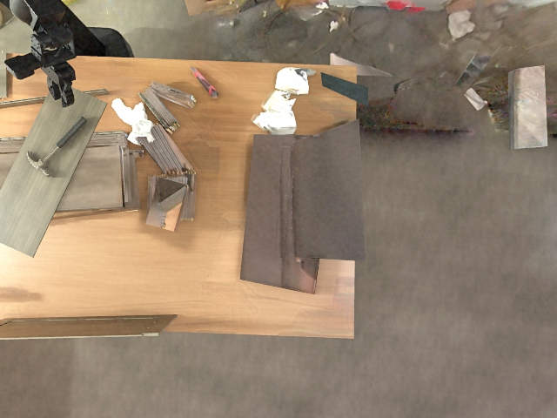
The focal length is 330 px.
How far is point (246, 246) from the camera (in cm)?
145.5
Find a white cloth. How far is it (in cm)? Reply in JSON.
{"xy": [139, 125], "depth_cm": 142.6}
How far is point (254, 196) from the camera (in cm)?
146.1
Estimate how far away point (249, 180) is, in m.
1.462
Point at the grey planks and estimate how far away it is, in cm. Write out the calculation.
Position in the image: (164, 144)
Edge pixels: (154, 161), (176, 145)
Span in pixels = √((176 - 154)² + (161 - 145)²) = 27 px
Actual span ≈ 12.0 cm
Distance from the camera = focal length × actual span / span in pixels = 330 × 12.0 / 27 = 146.7 cm
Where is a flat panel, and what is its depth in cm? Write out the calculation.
Position in the image: (37, 198)
Edge pixels: (6, 245), (80, 91)
Span in pixels = √((80 - 6)² + (245 - 91)²) = 171 px
Actual span ≈ 65.0 cm
Distance from the camera = focal length × actual span / span in pixels = 330 × 65.0 / 171 = 125.4 cm
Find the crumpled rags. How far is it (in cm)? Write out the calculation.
Position in the image: (276, 111)
Edge pixels: (268, 130), (291, 99)
Span in pixels = √((291 - 268)² + (130 - 99)²) = 39 px
Actual span ≈ 16.8 cm
Distance from the camera = focal length × actual span / span in pixels = 330 × 16.8 / 39 = 142.2 cm
